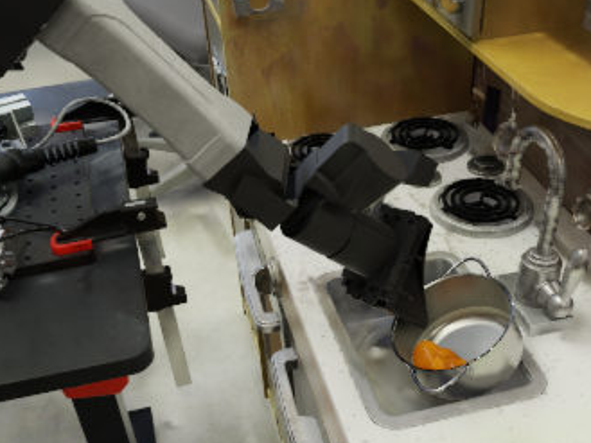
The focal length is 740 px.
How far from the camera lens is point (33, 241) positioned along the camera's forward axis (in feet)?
2.35

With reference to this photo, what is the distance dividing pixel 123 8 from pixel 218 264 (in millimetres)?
1288

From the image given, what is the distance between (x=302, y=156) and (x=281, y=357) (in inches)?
12.27

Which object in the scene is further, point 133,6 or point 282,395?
point 133,6

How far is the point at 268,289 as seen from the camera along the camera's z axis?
978mm

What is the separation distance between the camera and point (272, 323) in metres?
1.02

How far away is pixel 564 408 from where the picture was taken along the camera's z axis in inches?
27.51

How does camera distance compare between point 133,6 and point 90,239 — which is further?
point 133,6

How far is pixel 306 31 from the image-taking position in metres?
1.10

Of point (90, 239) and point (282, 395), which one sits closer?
point (90, 239)

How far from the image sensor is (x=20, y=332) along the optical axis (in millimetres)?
625

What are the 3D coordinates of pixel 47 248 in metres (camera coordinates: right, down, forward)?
(-0.235, 0.026, 0.706)

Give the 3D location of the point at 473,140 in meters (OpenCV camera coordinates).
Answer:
(0.270, -0.121, 1.151)

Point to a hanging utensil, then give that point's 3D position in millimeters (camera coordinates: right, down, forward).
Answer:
[582, 208], at (323, -13, 843)

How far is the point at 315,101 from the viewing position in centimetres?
116.5

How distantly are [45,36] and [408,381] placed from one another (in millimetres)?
513

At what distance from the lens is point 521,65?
764 millimetres

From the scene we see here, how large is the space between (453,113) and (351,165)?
0.62m

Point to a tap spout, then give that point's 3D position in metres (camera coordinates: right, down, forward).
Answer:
[555, 147], at (0.251, -0.070, 0.730)

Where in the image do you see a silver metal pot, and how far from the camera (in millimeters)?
[469, 312], 813 millimeters
